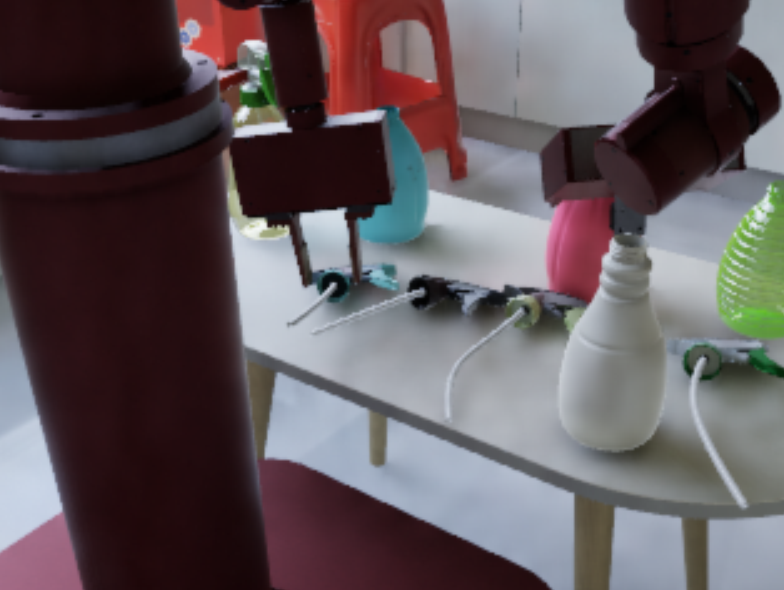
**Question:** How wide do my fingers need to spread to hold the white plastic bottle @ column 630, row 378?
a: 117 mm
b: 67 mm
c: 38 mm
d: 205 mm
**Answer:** b

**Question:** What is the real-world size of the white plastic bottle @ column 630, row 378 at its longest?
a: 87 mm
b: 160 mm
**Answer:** b

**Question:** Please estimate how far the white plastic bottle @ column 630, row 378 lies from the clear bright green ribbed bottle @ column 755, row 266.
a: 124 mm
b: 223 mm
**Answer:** b

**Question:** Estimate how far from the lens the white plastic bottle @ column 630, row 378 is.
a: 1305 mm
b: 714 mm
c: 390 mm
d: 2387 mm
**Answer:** b

